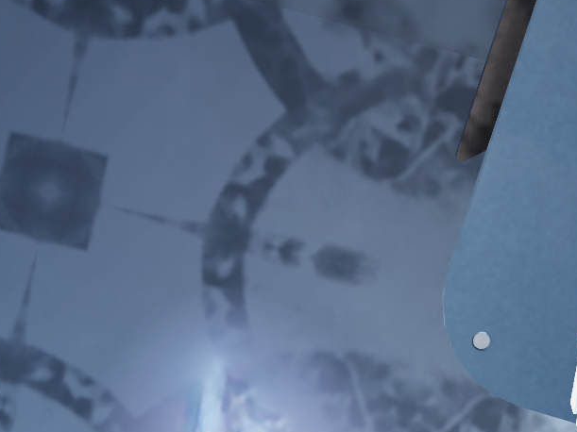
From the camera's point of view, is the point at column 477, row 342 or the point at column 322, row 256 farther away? the point at column 322, row 256
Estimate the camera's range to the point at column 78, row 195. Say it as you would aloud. nine hundred sixty millimetres
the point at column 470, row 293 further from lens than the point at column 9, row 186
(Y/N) N
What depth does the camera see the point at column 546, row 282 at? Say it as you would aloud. six hundred ninety-eight millimetres
